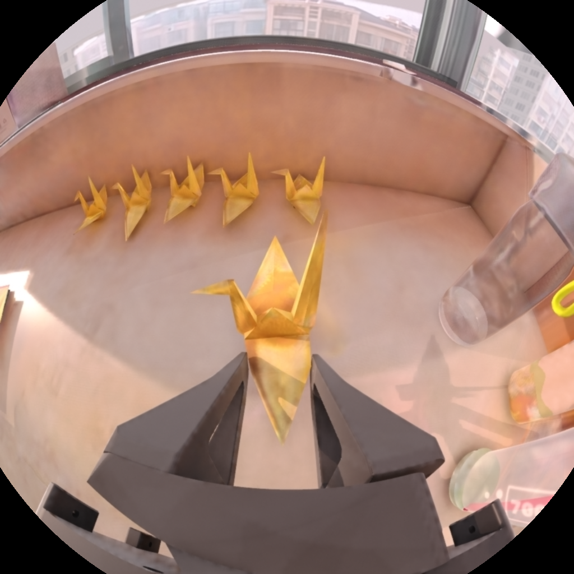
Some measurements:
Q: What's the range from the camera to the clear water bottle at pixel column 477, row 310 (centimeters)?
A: About 14.1 centimeters.
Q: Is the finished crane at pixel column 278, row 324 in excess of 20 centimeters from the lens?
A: No.
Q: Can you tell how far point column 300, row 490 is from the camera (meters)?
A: About 0.030 meters.
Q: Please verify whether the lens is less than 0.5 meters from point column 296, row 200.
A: Yes.
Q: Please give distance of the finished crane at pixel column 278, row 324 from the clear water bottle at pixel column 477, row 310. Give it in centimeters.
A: About 15.8 centimeters.
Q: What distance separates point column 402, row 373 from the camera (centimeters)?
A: About 16.4 centimeters.
